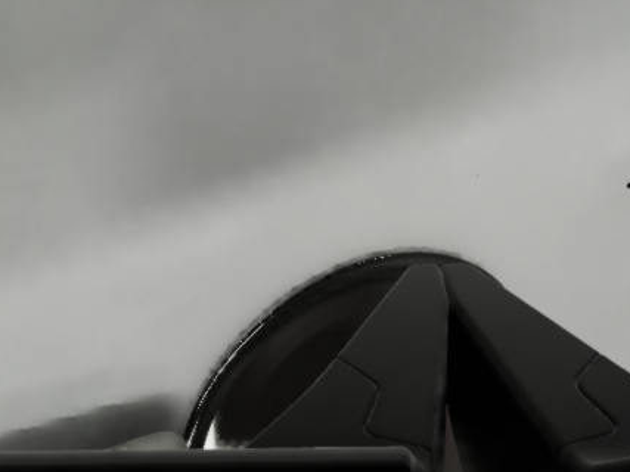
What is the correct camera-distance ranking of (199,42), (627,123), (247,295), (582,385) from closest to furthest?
(582,385) < (199,42) < (247,295) < (627,123)

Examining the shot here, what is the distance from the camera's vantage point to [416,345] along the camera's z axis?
0.081 metres

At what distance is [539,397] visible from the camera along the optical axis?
69mm

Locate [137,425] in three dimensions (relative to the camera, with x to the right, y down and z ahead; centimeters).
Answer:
(-3.6, 3.8, 15.9)

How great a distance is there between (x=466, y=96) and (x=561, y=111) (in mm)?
28

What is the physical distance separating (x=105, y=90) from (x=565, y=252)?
0.396ft

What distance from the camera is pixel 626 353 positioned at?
223mm

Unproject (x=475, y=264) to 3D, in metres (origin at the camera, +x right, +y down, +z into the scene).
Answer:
(0.038, 0.007, 0.183)

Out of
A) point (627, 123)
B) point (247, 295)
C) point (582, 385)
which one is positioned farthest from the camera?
point (627, 123)

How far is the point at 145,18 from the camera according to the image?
128 millimetres

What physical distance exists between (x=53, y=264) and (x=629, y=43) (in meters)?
0.133

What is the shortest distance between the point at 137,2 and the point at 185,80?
0.015 meters

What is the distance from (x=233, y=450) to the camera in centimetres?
4.1

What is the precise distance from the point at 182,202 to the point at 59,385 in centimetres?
4.1

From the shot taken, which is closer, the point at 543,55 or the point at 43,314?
the point at 43,314

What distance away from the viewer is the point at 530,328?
0.084m

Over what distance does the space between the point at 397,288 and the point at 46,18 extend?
0.069 metres

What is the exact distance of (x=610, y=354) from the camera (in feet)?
0.721

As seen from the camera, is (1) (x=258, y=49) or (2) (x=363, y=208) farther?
(2) (x=363, y=208)

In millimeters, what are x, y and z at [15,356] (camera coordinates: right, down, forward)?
(-53, 21, 142)

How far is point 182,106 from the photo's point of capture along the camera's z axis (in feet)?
0.449

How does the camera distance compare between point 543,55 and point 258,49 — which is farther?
point 543,55

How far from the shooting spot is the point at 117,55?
0.421 ft
